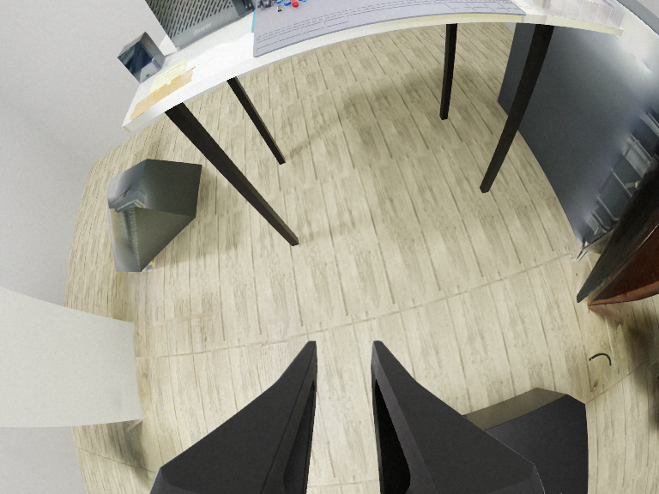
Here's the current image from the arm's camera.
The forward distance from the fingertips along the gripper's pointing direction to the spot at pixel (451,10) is 30.5 centimetres.
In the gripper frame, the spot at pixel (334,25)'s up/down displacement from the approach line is 22.9 centimetres up.
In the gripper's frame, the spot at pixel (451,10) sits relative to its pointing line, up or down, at 26.8 centimetres up.
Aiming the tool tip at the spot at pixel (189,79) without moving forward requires 22.4 centimetres left and 17.2 centimetres up.
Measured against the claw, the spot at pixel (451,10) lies right.
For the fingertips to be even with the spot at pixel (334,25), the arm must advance 31.3 centimetres.
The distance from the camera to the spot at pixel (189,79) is 33.6 centimetres.
